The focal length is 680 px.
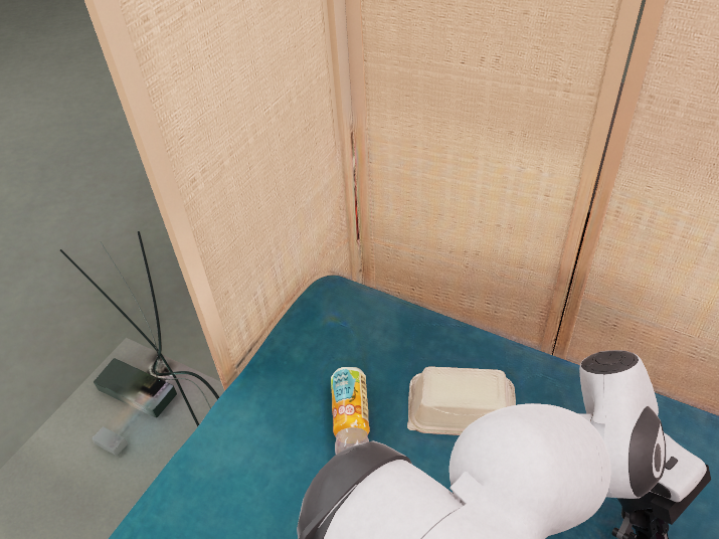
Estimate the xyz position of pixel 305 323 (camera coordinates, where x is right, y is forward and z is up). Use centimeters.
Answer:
(-10.5, 132.0, -10.4)

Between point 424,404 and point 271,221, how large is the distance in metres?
0.429

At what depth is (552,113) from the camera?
1.206 meters

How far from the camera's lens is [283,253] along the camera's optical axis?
132.4 centimetres

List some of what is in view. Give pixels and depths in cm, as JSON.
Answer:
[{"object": "dark rectangular box", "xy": [155, 389], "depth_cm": 204.6}, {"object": "orange juice bottle", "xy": [347, 414], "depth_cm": 110.8}]

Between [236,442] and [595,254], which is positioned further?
[595,254]

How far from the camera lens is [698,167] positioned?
3.774ft

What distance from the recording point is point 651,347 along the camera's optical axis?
1475mm

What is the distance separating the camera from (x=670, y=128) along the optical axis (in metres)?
1.130

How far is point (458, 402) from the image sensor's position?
1119 mm

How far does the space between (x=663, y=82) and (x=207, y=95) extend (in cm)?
72.0

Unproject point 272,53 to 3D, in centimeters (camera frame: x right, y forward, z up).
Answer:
(-13.9, 107.9, 34.2)

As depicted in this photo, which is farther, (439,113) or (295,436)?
(439,113)

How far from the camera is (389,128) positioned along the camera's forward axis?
4.436 feet

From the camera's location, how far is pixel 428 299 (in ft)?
5.462

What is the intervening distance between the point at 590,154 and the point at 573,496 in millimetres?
844

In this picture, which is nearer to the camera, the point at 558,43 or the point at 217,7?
the point at 217,7

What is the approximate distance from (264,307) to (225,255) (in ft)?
0.679
